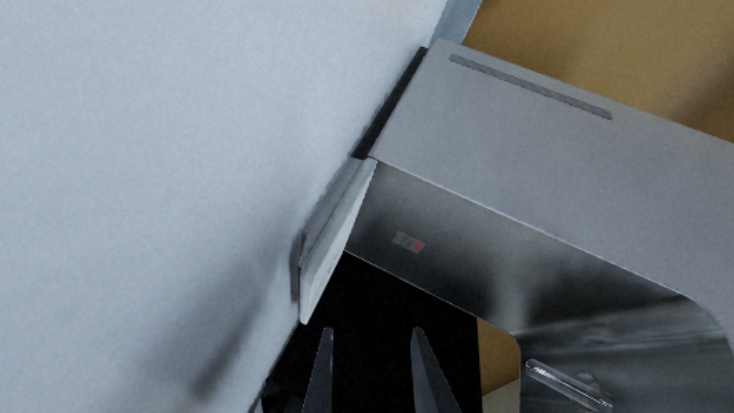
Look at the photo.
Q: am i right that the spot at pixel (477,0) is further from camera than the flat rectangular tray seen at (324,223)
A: yes
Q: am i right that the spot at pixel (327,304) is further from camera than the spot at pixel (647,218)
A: yes
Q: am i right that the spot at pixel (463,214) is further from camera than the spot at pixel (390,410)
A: no
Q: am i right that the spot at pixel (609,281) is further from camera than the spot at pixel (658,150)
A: no
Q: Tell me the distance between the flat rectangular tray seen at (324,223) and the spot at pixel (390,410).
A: roughly 355 mm
